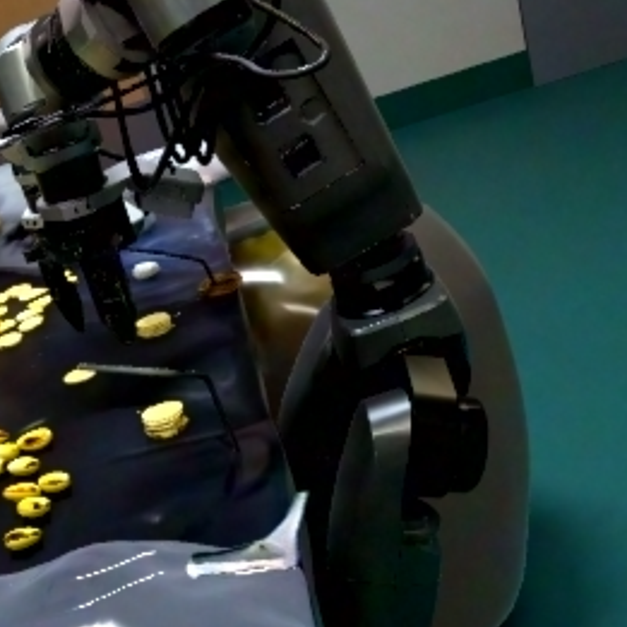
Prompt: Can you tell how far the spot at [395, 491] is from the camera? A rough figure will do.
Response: about 41 inches

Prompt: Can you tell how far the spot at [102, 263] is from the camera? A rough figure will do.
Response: about 35 inches

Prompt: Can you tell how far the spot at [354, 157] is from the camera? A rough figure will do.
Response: about 40 inches

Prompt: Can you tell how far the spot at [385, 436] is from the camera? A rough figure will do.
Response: about 41 inches

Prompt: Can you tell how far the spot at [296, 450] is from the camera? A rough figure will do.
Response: about 51 inches

